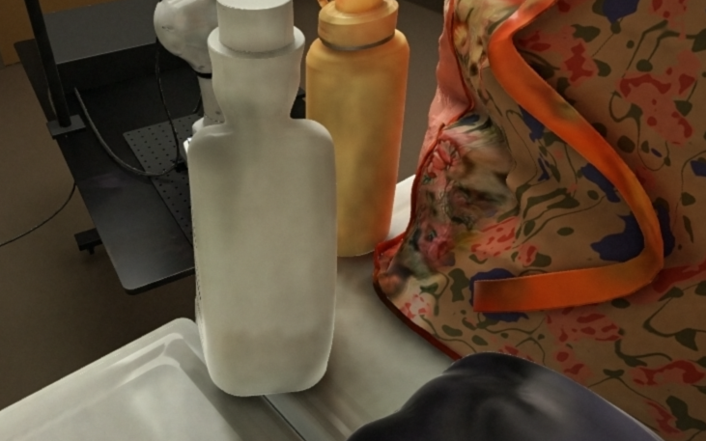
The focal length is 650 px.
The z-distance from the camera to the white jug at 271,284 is 16.2in.
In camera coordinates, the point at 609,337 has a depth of 17.8in.
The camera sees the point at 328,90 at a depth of 21.1in.
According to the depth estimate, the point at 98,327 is 80.0in from the camera.
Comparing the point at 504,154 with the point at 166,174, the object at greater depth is the point at 166,174.
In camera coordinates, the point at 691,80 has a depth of 14.8in.
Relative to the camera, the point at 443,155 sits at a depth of 21.7in.
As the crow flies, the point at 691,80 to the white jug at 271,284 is 10.6in.
